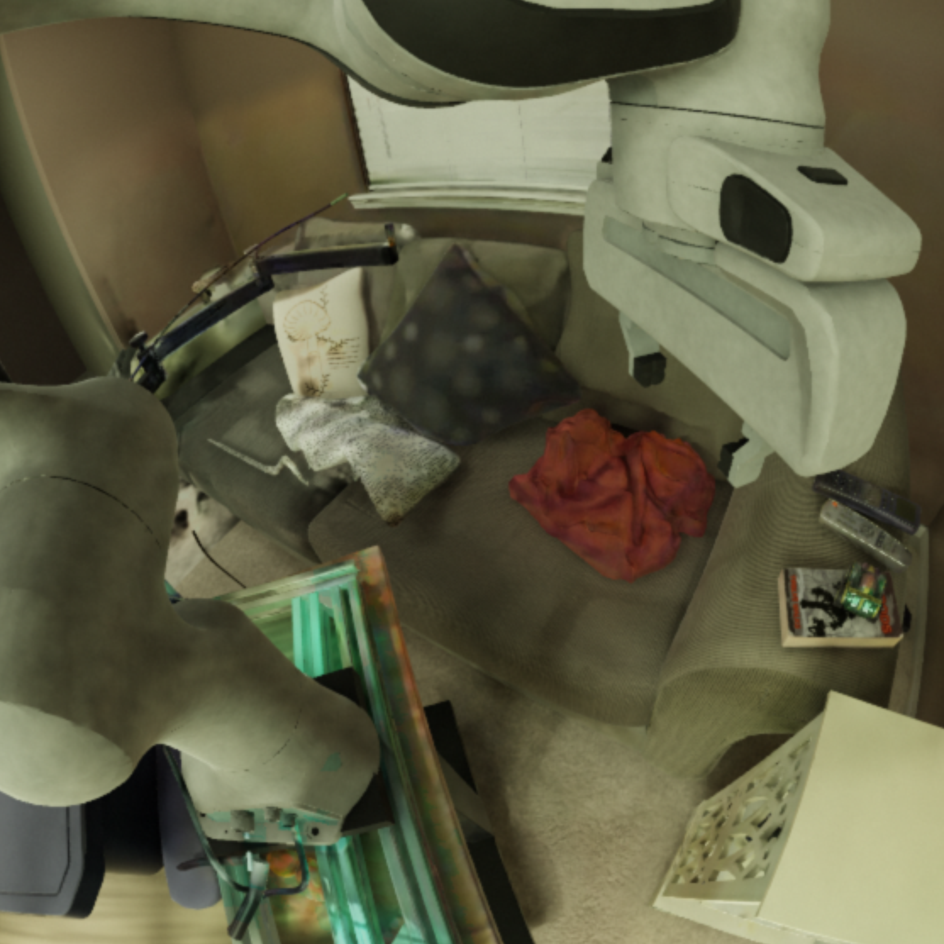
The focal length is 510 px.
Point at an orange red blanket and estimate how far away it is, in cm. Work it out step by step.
Pixel: (595, 497)
Edges: (545, 432), (679, 535)
Size in pixels = √((679 − 545)² + (535 − 432)²) = 169 px
Real size ≈ 35.2 cm
Distance = focal length × real size / size in pixels = 510 × 35.2 / 169 = 106.2 cm
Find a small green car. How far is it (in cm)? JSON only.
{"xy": [868, 607], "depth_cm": 51.1}
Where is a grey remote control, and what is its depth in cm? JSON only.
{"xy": [836, 512], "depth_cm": 65.7}
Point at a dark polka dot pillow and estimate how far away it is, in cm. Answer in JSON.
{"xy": [465, 390], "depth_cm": 123.2}
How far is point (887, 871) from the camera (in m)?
0.311
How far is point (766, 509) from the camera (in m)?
0.773
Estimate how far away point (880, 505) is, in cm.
64.3
